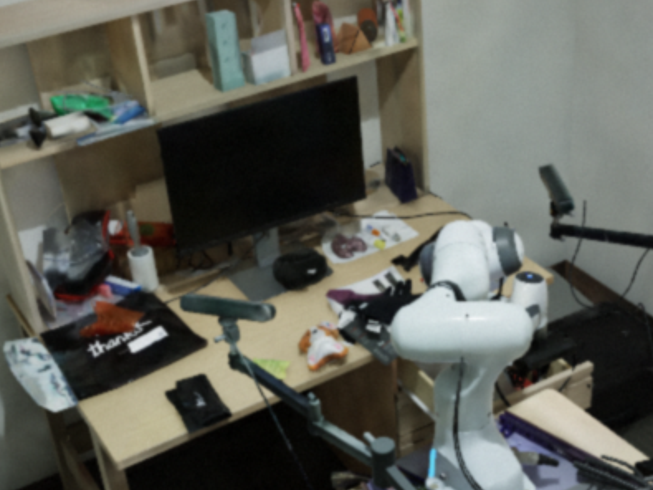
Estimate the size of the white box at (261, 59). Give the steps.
True size ≈ 12.0 cm
Edge pixels: (243, 65), (287, 52)
Size in the image = √((287 − 243)² + (65 − 52)²) = 46 px
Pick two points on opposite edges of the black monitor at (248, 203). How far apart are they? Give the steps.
True size ≈ 53.0 cm
Edge pixels: (173, 224), (363, 173)
Size in the image = √((363 − 173)² + (224 − 173)²) = 197 px
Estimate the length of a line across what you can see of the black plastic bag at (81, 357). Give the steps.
True size ≈ 42.2 cm
Edge pixels: (19, 382), (181, 318)
Size in the image = √((181 − 19)² + (382 − 318)²) = 174 px
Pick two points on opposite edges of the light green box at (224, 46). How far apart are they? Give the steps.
True size ≈ 19.7 cm
Edge pixels: (220, 11), (229, 89)
Size in the image = √((229 − 220)² + (89 − 11)²) = 79 px
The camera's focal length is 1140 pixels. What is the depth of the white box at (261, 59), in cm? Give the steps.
Distance = focal length × true size ÷ size in the image = 1140 × 12.0 ÷ 46 = 297.4 cm
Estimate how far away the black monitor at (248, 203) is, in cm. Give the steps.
Distance = focal length × true size ÷ size in the image = 1140 × 53.0 ÷ 197 = 306.7 cm
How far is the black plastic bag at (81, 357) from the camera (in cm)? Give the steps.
Distance = focal length × true size ÷ size in the image = 1140 × 42.2 ÷ 174 = 276.5 cm
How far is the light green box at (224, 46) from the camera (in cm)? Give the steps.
Distance = focal length × true size ÷ size in the image = 1140 × 19.7 ÷ 79 = 284.3 cm
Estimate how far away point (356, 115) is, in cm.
293.3
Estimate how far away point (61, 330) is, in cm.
287.1
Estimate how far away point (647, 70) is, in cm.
352.4
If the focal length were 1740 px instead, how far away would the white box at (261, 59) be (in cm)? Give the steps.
Distance = focal length × true size ÷ size in the image = 1740 × 12.0 ÷ 46 = 453.9 cm
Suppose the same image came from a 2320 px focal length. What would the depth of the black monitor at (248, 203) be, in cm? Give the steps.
Distance = focal length × true size ÷ size in the image = 2320 × 53.0 ÷ 197 = 624.2 cm
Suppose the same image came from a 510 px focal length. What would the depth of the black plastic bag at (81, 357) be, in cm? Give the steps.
Distance = focal length × true size ÷ size in the image = 510 × 42.2 ÷ 174 = 123.7 cm
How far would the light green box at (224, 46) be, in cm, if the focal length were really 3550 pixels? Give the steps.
Distance = focal length × true size ÷ size in the image = 3550 × 19.7 ÷ 79 = 885.3 cm
